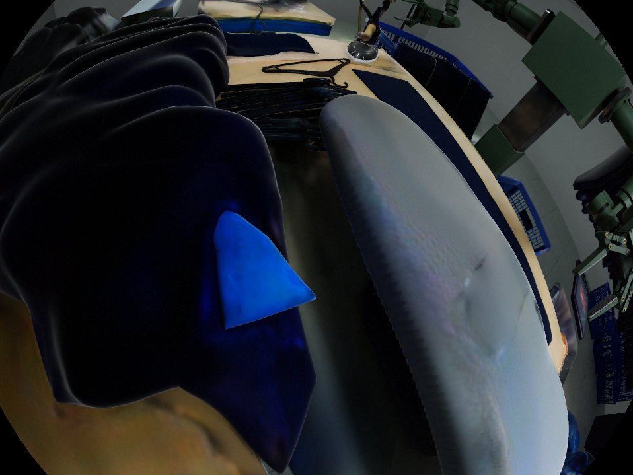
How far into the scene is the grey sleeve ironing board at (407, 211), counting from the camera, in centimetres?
24.8 cm
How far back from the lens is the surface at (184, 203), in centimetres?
25.0 cm
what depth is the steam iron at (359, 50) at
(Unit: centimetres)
72.6 cm
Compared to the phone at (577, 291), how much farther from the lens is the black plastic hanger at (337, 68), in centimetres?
48.0 cm
